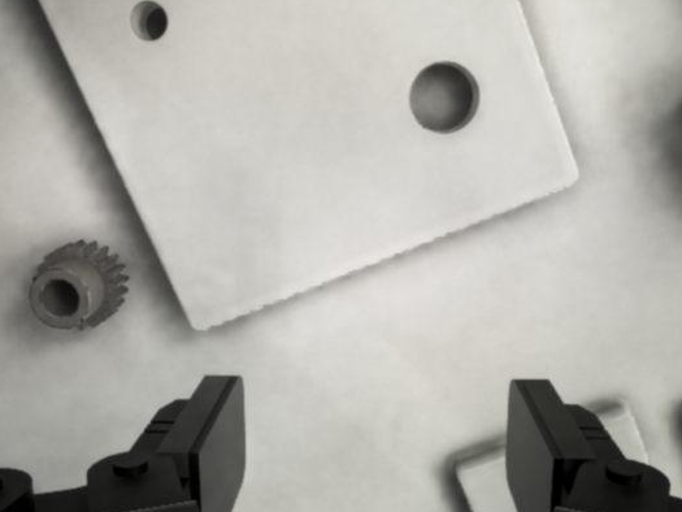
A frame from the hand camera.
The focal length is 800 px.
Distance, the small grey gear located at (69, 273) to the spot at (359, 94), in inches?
About 3.3in.
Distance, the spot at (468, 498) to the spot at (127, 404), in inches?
About 3.9in.
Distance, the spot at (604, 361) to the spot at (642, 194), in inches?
About 1.8in.
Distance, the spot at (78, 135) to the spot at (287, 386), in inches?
About 3.5in.
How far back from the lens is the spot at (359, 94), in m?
It's about 0.193m away.
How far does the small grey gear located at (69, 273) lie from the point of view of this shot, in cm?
Somewhere near 19.8cm.
